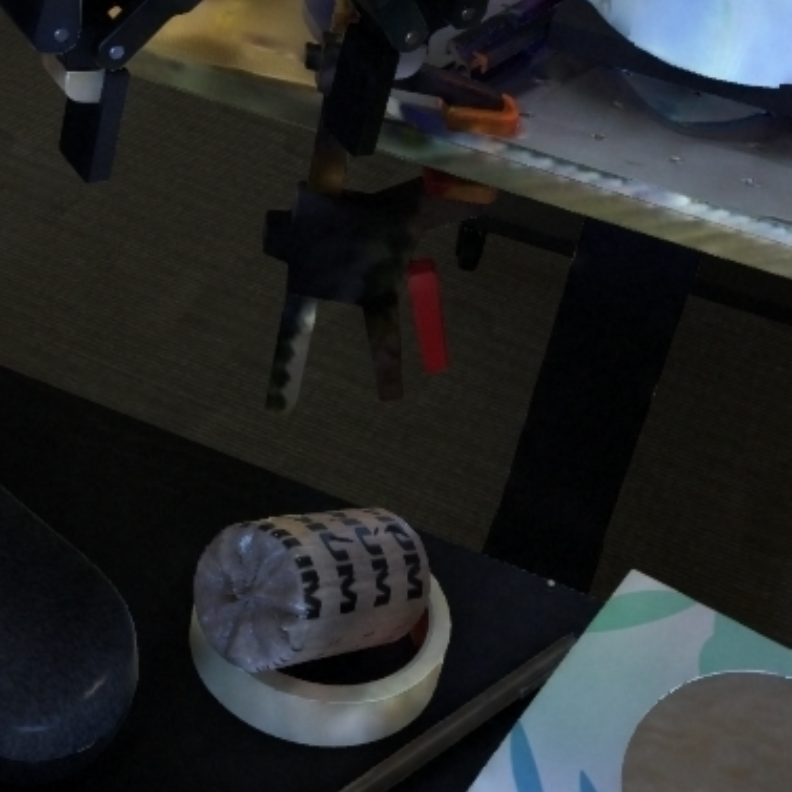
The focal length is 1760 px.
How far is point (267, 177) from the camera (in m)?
2.294
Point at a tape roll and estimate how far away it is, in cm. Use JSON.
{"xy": [274, 711], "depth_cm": 61.0}
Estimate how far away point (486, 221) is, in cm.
211.8
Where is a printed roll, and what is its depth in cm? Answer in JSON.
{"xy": [265, 616], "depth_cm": 59.1}
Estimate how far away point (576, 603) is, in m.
0.691
